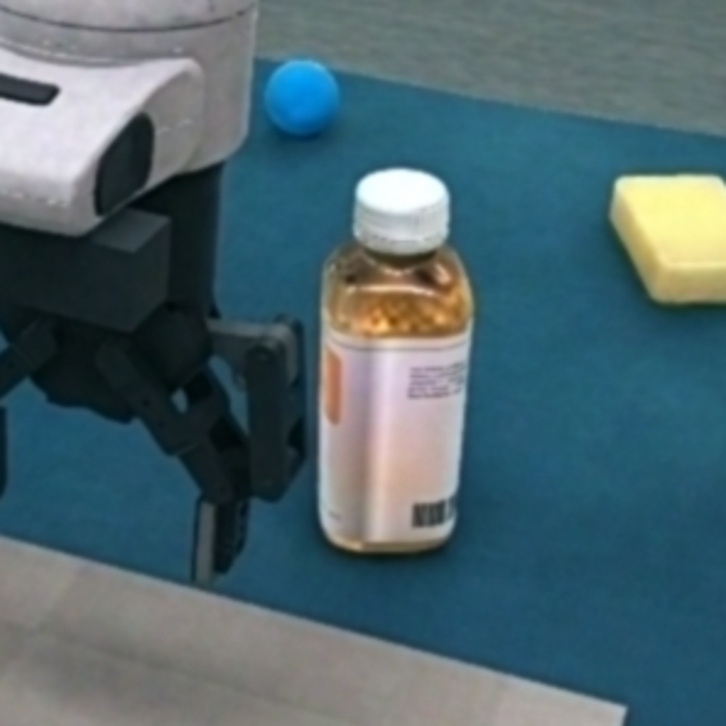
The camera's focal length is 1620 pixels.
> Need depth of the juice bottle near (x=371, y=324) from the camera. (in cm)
approximately 68.2 centimeters
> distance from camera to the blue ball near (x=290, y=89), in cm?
approximately 109.5 centimeters
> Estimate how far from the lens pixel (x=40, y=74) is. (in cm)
approximately 45.3 centimeters
